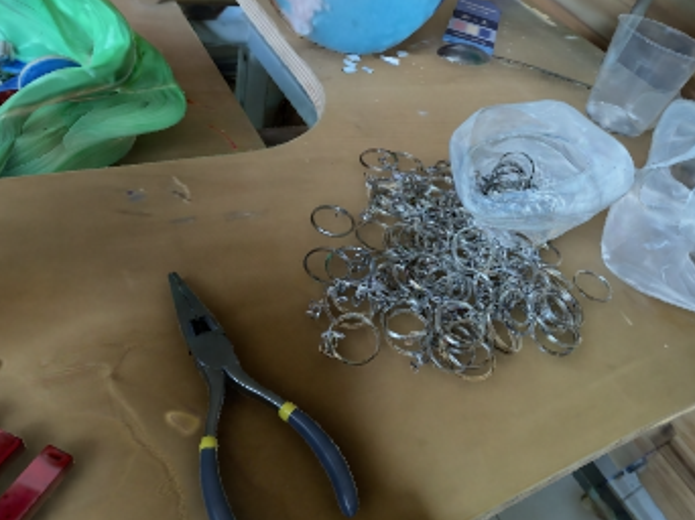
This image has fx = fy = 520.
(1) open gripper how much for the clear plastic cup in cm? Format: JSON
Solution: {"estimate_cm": 6.8}
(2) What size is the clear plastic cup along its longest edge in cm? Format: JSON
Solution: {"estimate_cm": 10.8}
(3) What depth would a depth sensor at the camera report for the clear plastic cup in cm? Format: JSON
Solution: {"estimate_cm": 43.9}
